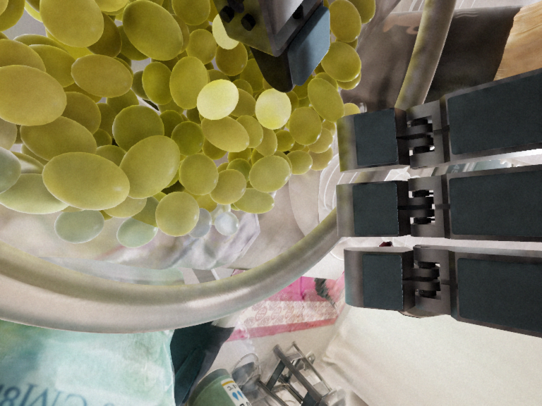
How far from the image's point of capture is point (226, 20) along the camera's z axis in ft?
0.265

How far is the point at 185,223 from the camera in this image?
0.383 ft

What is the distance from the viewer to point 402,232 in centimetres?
11.8

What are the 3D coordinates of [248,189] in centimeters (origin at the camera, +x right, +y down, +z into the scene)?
(-1.3, -0.8, 15.9)

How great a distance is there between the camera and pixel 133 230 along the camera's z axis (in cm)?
11.9

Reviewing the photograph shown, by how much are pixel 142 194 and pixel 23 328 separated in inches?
10.83

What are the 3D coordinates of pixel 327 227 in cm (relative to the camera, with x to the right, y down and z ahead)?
(3.8, 1.6, 18.3)

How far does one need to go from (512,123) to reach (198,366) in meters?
0.604

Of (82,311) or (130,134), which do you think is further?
(130,134)

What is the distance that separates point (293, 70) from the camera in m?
0.097

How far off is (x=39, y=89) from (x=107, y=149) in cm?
3.9

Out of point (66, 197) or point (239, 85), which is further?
point (239, 85)

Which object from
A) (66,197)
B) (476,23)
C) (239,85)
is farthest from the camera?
(476,23)

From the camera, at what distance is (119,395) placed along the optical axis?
12.36 inches

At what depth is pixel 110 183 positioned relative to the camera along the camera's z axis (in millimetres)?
84

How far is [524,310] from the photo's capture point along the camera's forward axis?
0.298 ft

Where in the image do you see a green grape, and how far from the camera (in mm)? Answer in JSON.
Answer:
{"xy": [272, 100], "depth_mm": 135}

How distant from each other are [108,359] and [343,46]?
396 millimetres
